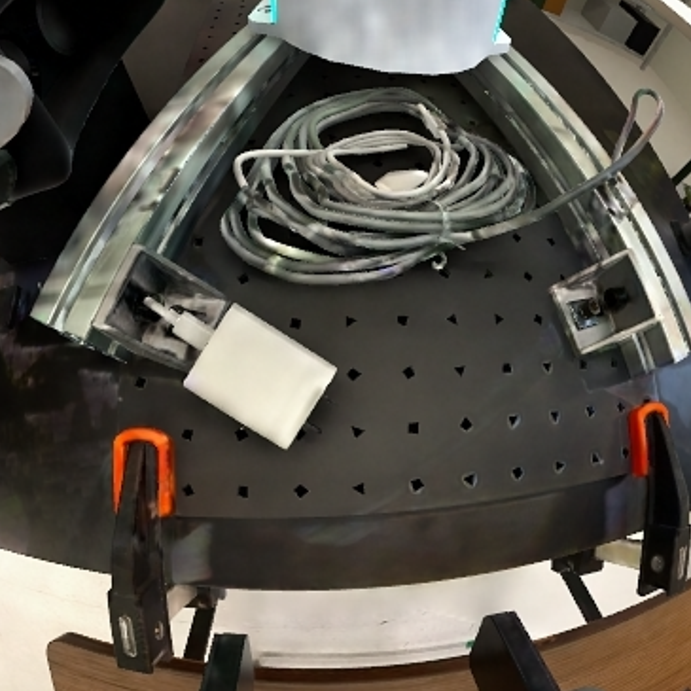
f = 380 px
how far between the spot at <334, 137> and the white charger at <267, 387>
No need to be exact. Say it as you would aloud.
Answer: seventeen centimetres
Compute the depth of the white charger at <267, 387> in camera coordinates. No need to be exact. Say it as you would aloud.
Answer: fourteen centimetres
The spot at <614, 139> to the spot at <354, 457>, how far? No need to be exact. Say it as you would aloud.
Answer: thirty-eight centimetres
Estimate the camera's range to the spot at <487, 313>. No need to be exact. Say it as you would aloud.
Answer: eighteen centimetres
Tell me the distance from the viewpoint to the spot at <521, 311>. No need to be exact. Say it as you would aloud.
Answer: nineteen centimetres
